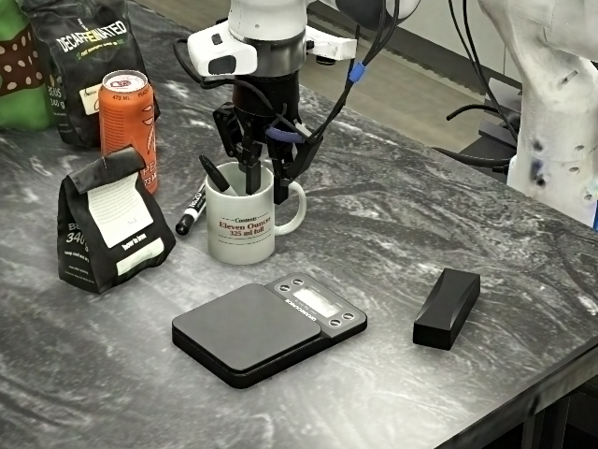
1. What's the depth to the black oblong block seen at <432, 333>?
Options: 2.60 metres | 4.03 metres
2.60 metres
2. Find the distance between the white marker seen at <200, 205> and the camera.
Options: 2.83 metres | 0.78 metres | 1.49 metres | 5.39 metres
2.83 metres
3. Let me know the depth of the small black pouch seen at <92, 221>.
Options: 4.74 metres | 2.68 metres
2.68 metres
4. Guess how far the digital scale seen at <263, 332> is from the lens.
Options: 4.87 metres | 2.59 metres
2.59 metres
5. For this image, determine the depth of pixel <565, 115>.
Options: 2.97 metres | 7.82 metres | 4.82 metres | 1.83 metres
2.97 metres
